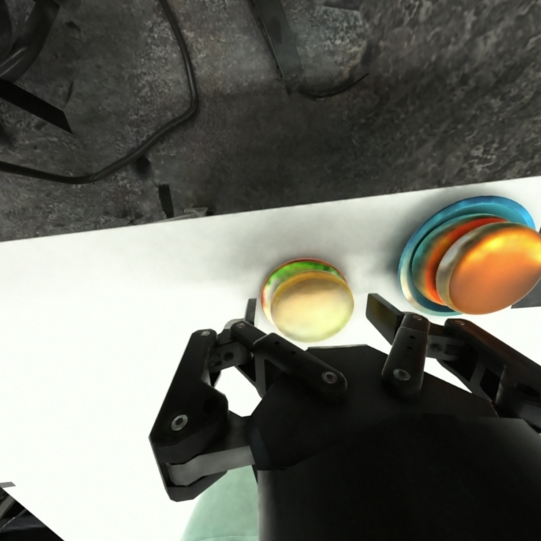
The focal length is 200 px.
the spot at <417, 378> distance from viewpoint	68 millimetres
the toy food at <491, 273> distance from viewpoint	127 millimetres
the spot at <155, 61> distance from viewpoint	730 millimetres
the spot at <62, 146> distance from viewpoint	818 millimetres
the spot at <140, 528> distance from viewpoint	326 millimetres
the spot at <208, 154> distance from viewpoint	832 millimetres
